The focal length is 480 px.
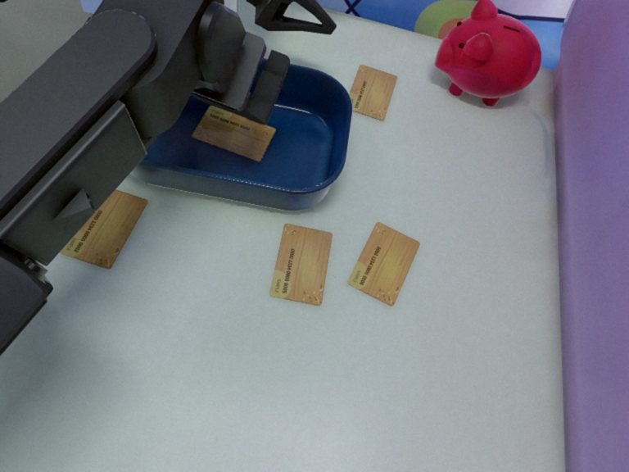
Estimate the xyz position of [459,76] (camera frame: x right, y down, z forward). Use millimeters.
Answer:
(187, -205, 612)

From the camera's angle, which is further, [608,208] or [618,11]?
[618,11]

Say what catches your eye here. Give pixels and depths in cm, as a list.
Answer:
- wood-patterned card (386,283): 50.9 cm
- red toy pig (497,64): 58.2 cm

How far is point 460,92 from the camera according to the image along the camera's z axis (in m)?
0.647

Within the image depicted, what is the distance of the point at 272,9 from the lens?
0.520 metres

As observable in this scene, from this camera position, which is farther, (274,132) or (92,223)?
(274,132)

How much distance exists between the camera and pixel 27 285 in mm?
237

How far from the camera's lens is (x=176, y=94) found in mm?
324

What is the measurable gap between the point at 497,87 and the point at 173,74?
44.6 cm

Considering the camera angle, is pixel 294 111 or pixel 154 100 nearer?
pixel 154 100

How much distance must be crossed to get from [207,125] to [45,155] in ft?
1.081

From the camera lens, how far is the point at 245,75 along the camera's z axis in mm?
417

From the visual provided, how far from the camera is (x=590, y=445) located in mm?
396

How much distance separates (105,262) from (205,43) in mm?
259

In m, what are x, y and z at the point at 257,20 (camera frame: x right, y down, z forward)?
(-0.064, -0.243, 0.539)

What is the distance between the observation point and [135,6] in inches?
11.86

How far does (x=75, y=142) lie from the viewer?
26.7cm

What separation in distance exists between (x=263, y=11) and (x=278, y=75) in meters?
0.134
